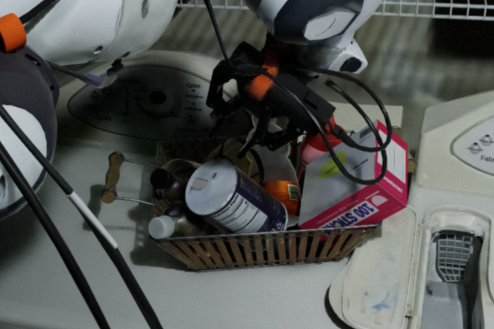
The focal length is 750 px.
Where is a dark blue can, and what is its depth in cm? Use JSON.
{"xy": [238, 211], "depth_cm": 100.7}
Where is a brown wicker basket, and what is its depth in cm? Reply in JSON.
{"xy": [184, 254], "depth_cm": 107.1}
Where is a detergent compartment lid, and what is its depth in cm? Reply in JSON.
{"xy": [382, 300], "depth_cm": 103.1}
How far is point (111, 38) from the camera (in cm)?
56.0
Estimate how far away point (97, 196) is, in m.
1.284
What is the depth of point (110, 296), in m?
1.078
